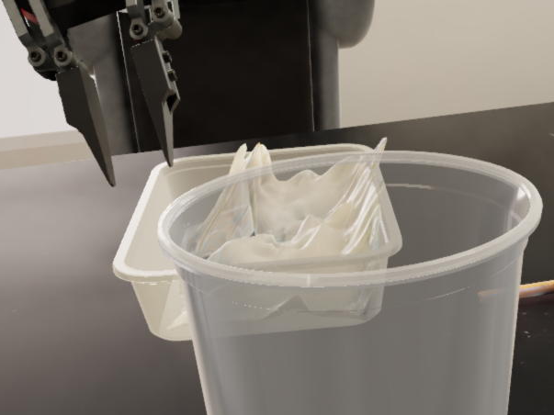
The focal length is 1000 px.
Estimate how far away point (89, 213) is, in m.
0.593
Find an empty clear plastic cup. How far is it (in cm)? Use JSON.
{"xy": [346, 260], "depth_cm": 26.3}
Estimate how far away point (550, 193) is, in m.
0.564
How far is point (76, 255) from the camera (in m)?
0.528
